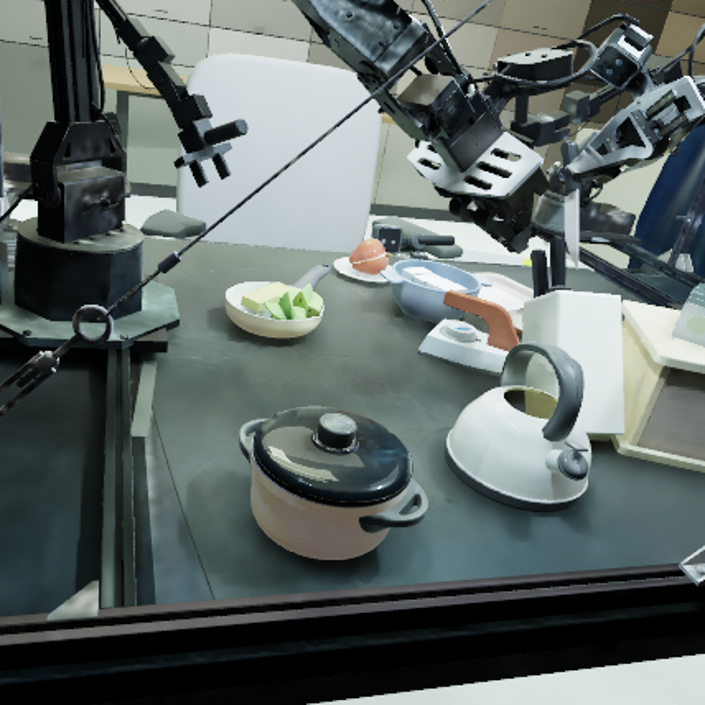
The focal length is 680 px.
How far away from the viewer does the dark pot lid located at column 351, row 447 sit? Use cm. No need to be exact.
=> around 48 cm
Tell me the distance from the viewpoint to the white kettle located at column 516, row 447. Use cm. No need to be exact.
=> around 56 cm
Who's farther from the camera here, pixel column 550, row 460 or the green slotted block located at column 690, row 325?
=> the green slotted block located at column 690, row 325
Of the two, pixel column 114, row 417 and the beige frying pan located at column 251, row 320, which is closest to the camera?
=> pixel column 114, row 417
